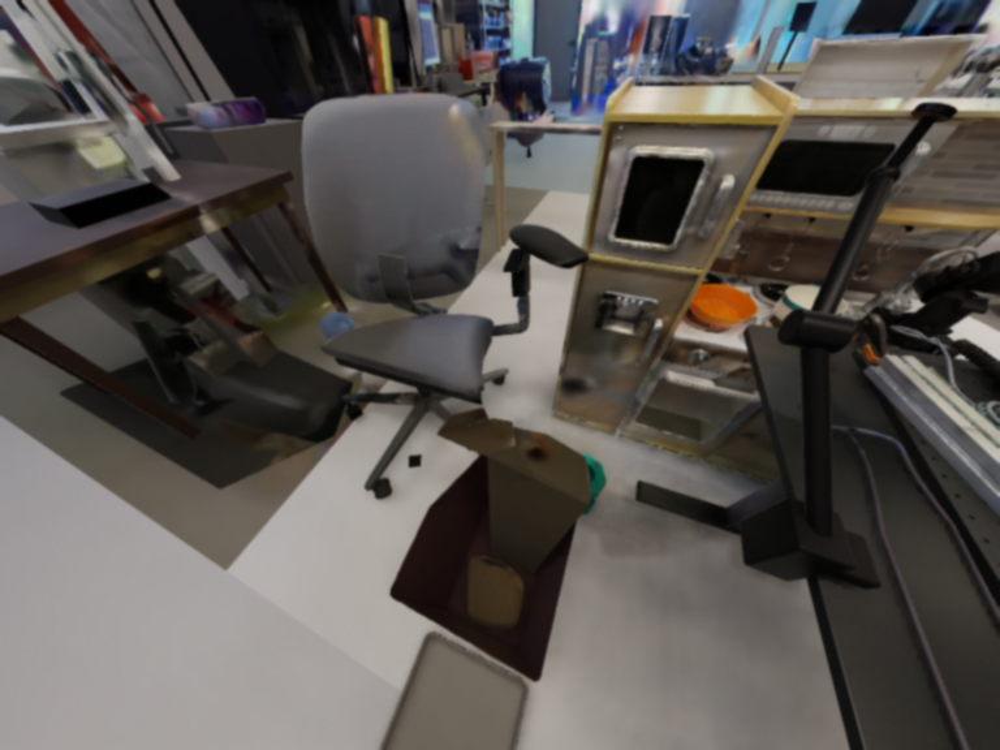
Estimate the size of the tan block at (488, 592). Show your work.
Physical span: about 15.8 cm
Endpoints: (467, 592), (523, 592)
Apparent span = 523 - 467 = 56 px
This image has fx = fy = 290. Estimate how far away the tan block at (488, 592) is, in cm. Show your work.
Depth = focal length * physical span / apparent span = 290 * 15.8 / 56 = 81.8 cm
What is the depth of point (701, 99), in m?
0.570
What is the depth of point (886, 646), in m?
0.280
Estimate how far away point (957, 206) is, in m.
0.665
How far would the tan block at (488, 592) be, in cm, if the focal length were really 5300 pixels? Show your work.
Depth = focal length * physical span / apparent span = 5300 * 15.8 / 56 = 1495.4 cm
